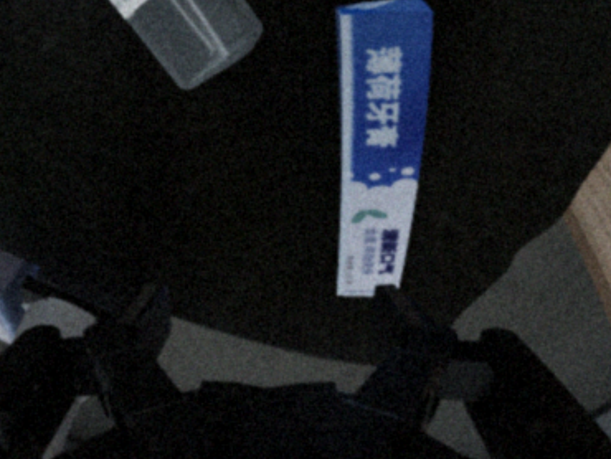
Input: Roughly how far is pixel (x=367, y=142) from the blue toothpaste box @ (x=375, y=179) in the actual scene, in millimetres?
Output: around 28 mm
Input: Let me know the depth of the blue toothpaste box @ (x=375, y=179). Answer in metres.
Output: around 0.25 m
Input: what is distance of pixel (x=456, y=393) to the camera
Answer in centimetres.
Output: around 10 cm
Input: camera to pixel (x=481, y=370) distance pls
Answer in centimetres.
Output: around 10 cm
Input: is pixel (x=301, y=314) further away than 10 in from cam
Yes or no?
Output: yes
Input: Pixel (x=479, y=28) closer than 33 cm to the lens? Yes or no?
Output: yes
